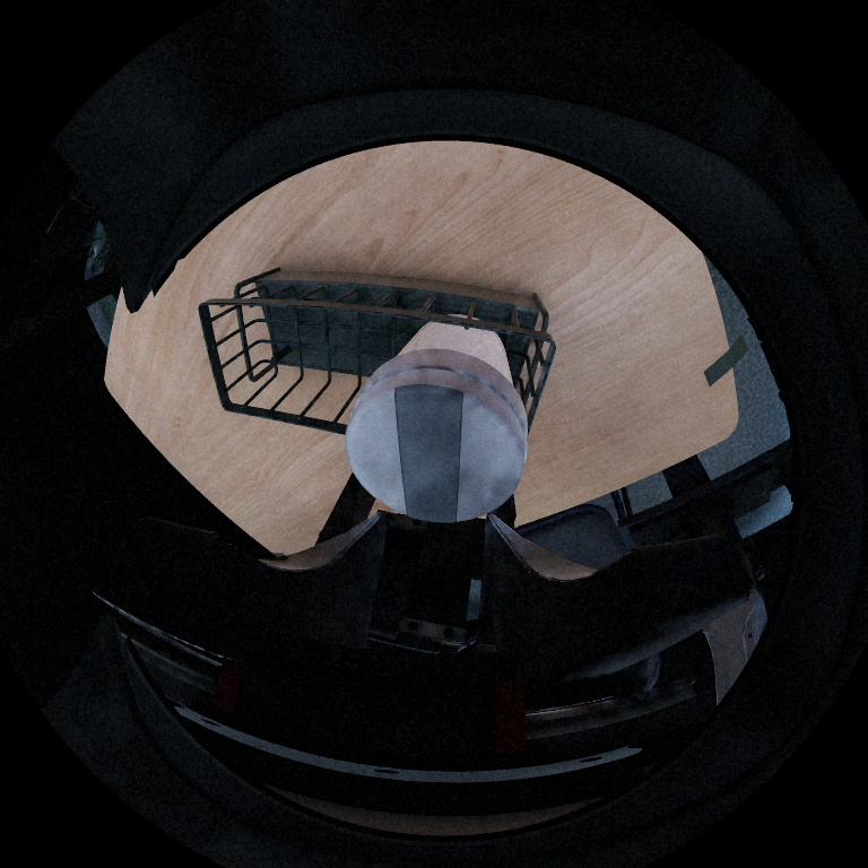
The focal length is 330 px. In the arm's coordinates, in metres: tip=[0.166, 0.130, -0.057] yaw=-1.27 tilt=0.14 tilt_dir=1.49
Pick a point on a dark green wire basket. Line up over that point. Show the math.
Dark green wire basket: pixel (389, 310)
Going straight down, the gripper lands at: (438, 495)
Error right in the image ~ -0.038 m
Error up in the image ~ 0.064 m
Image right, in the arm's axes = (cos(yaw), sin(yaw)) = (cos(-1.27), sin(-1.27)) = (0.296, -0.955)
Image up, in the arm's axes = (-sin(yaw), cos(yaw)) = (0.955, 0.296)
Move = error right * image right + error up * image up = -0.038 * (0.296, -0.955) + 0.064 * (0.955, 0.296) = (0.050, 0.055) m
Goal = tip + move = (0.166, 0.130) + (0.050, 0.055) = (0.216, 0.185) m
Length of the move = sqrt(0.050**2 + 0.055**2) = 0.074 m
Already lined up (within 0.02 m)? 0.074 >= 0.02, so no
